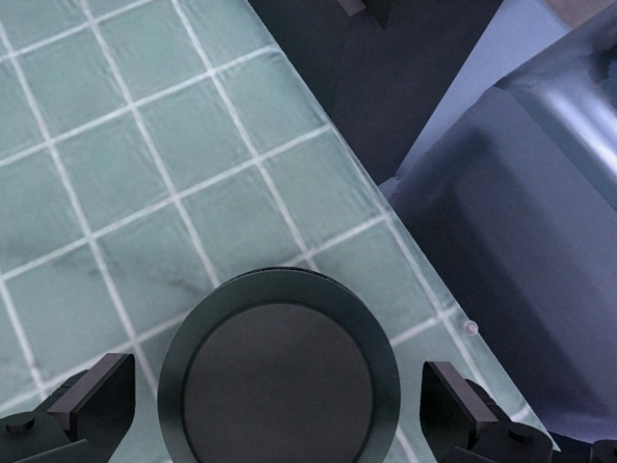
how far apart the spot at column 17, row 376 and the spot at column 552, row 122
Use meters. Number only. 0.298
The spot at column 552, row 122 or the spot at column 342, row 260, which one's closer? spot at column 342, row 260
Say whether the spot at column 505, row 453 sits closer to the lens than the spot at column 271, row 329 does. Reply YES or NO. YES
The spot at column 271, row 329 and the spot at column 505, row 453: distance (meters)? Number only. 0.059
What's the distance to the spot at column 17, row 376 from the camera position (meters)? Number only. 0.183
